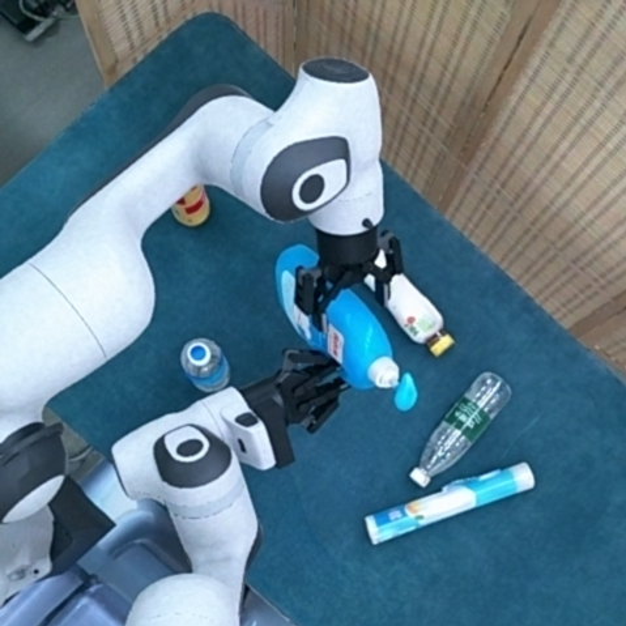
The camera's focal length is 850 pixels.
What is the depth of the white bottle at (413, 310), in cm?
147.0
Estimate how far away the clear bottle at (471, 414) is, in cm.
145.4
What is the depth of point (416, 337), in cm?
145.5
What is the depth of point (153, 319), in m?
1.435
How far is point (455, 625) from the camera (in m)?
1.460
